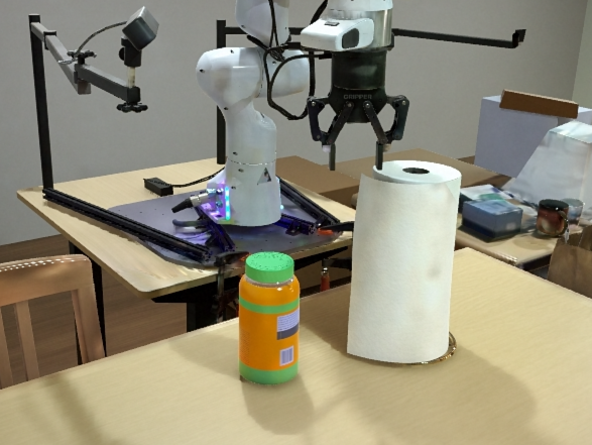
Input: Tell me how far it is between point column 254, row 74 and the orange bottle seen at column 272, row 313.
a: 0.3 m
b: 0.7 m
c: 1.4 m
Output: b
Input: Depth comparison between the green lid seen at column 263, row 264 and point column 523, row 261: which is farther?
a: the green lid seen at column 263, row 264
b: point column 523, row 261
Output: b
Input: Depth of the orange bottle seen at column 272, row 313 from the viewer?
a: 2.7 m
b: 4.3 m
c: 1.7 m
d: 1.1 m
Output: d
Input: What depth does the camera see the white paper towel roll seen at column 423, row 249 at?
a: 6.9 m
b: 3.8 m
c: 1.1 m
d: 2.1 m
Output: c
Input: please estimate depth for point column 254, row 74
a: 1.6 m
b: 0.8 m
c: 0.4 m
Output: a
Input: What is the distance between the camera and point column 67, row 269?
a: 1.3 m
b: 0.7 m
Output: a
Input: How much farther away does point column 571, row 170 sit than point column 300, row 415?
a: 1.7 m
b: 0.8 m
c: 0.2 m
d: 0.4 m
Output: a
